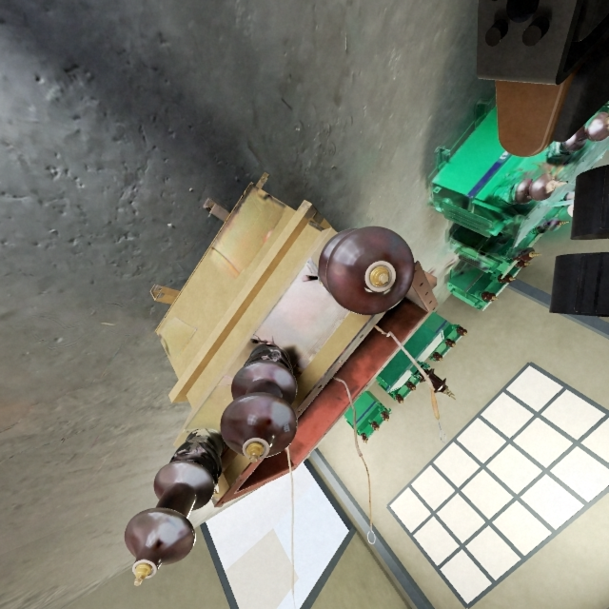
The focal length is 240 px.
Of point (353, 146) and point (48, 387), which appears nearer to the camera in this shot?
point (48, 387)

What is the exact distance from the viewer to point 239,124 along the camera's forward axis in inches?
34.42

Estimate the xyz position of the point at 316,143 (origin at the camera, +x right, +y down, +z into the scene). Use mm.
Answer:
(55, -741, 1115)

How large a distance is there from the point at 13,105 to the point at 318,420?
3.962 feet

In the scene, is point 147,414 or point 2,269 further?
point 147,414

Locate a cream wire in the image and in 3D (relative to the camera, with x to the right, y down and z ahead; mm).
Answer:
(422, 371), at (178, 101, 367)

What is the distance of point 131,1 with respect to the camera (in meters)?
0.578

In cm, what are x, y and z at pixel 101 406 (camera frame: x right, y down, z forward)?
(-101.7, 51.2, 121.4)

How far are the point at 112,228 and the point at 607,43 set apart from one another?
1.059 metres

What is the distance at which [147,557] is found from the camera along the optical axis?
426mm

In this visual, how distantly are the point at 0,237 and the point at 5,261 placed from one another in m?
0.073

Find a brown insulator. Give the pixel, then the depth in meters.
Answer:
[270,383], 0.490 meters

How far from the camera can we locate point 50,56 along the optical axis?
1.814 feet

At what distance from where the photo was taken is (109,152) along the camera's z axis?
704mm

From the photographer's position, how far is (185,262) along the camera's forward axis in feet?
3.425

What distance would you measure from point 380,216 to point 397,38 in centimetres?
90.7

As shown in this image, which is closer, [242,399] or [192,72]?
[242,399]

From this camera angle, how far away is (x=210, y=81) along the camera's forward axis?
2.478 ft

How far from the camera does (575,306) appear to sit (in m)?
0.089
